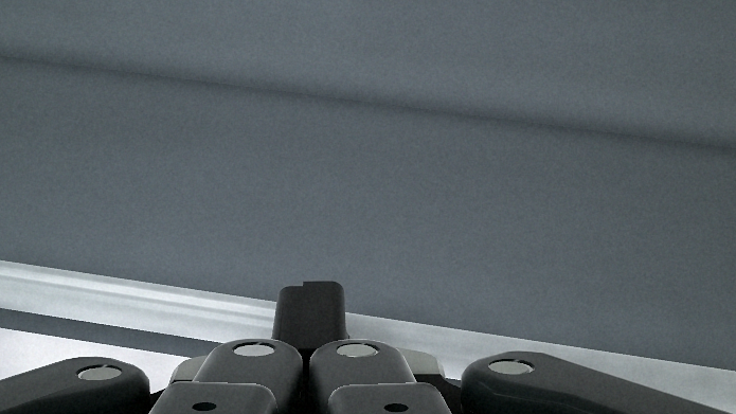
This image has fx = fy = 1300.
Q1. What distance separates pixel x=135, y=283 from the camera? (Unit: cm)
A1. 21.7 centimetres

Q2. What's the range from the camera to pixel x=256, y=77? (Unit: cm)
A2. 30.3 centimetres

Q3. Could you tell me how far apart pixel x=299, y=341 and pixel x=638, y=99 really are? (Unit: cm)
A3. 14.3 centimetres

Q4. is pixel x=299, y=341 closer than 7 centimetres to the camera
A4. nope

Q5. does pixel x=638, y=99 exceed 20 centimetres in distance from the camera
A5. yep

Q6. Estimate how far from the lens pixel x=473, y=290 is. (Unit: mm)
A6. 247 millimetres

